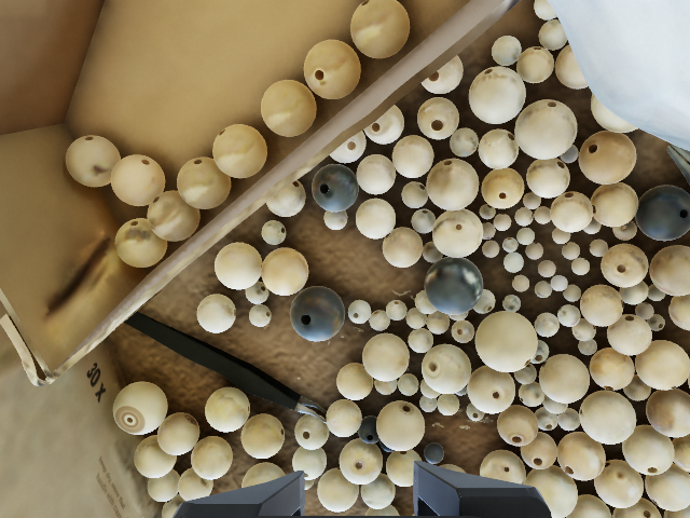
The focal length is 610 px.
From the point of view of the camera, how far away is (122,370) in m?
0.366

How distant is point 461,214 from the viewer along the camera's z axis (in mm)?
282

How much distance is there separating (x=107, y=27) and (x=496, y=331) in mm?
229

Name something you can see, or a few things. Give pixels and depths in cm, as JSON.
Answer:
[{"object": "large dark bead", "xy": [316, 315], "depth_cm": 30.1}, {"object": "medium bead", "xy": [616, 207], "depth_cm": 26.6}, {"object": "pale bead", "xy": [498, 348], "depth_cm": 28.7}]

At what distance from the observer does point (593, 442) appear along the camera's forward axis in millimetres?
310

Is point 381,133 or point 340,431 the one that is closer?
point 381,133

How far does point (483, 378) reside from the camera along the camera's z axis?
1.001 feet

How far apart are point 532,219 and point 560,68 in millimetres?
69

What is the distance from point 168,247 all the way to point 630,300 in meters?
0.228

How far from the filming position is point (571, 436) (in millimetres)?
315

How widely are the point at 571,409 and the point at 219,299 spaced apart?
0.192m

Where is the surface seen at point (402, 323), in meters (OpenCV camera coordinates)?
(0.031, 0.034, 0.324)

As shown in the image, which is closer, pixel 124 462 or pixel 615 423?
pixel 615 423

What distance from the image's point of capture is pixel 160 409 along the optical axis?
1.138 feet

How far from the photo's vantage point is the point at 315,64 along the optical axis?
0.251 m

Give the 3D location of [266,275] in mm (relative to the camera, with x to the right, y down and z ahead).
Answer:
(-38, 8, 304)

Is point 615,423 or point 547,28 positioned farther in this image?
point 615,423

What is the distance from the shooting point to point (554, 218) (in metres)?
0.279
